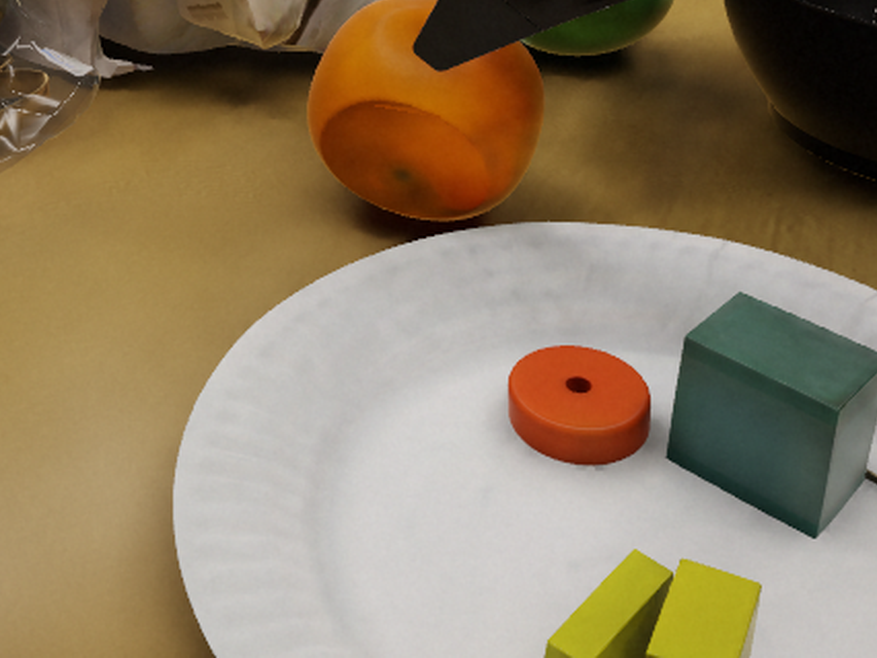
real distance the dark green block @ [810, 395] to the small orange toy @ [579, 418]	5.8 centimeters
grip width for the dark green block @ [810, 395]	5.0 centimeters
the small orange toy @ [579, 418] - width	3.6 centimeters
